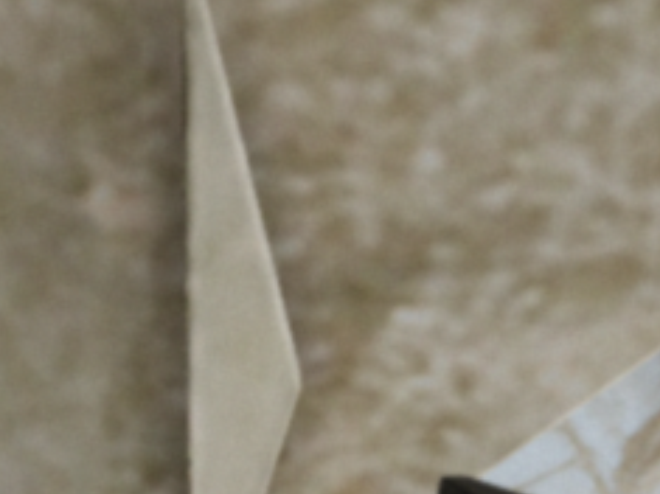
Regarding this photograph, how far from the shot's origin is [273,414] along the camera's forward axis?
0.393 feet

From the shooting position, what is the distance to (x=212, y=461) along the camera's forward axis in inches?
4.75

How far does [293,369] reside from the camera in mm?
118

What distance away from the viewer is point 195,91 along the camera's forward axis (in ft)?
0.355

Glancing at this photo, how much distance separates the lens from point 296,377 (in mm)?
119

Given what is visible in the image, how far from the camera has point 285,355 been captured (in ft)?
0.386

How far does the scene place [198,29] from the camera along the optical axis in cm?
10.7

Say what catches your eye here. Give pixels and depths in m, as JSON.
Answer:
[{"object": "triangular offcut", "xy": [254, 349], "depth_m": 0.117}]
